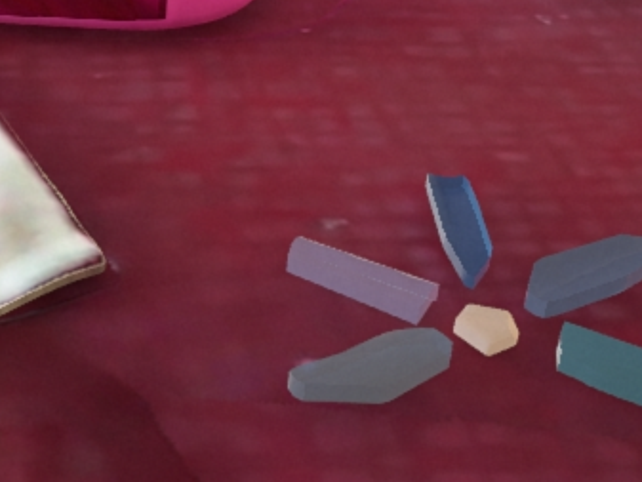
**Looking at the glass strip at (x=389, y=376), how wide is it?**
Roughly 1 cm

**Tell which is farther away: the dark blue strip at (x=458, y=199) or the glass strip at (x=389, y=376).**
The dark blue strip

